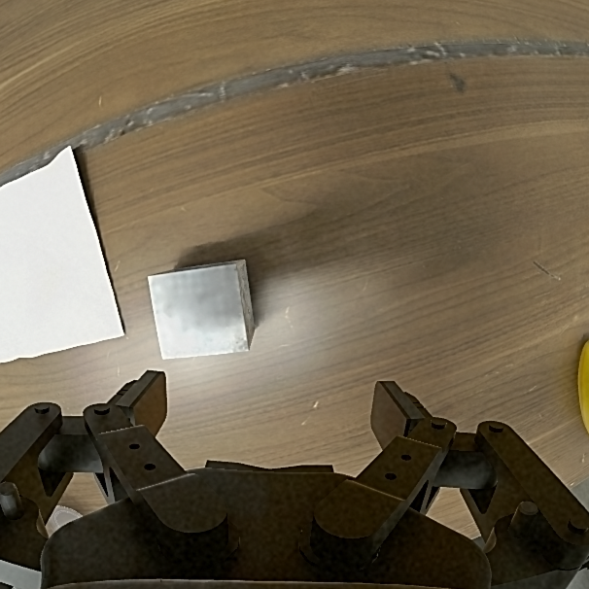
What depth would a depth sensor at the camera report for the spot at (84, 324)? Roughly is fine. Estimated at 25 centimeters.
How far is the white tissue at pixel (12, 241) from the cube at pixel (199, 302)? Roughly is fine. Estimated: 19 centimeters.
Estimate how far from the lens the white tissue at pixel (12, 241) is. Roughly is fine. Maybe 24 centimeters.
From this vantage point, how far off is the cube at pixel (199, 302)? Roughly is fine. Looks like 20 centimeters.
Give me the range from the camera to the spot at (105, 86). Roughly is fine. Close to 23 centimeters.
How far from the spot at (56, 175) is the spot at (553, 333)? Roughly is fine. Looks like 44 centimeters.
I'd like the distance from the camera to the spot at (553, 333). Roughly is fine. Looks like 27 centimeters.
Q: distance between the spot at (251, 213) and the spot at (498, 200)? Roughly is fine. They're about 19 centimeters apart.
